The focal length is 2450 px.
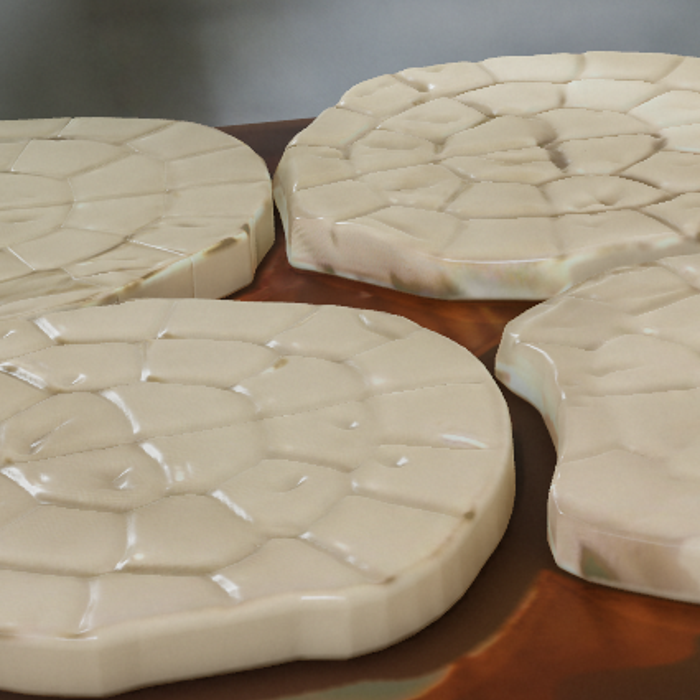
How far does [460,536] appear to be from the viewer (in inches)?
30.38

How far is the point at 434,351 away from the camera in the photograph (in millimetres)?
898

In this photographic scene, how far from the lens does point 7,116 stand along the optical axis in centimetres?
191.0

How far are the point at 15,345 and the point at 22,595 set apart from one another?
0.653ft

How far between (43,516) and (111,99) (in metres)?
1.158

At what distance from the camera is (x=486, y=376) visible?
0.879m

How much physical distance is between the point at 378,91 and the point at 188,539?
47.2 centimetres

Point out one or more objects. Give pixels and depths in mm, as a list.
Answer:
- cream patterned disc (346, 475): 813 mm

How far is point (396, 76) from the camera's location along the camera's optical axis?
122.3 centimetres

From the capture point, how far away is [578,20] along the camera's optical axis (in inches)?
77.16

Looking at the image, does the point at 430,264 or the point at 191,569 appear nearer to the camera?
the point at 191,569

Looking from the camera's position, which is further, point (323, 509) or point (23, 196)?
point (23, 196)

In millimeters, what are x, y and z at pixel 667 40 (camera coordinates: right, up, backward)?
(257, 251, -1979)

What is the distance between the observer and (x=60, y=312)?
3.125 ft

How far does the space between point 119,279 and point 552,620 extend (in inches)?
11.46

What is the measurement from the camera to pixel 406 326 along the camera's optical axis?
3.022 feet

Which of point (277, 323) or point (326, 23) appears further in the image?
point (326, 23)

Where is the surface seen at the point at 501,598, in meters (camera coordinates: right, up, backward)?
(0.048, -0.079, -0.777)
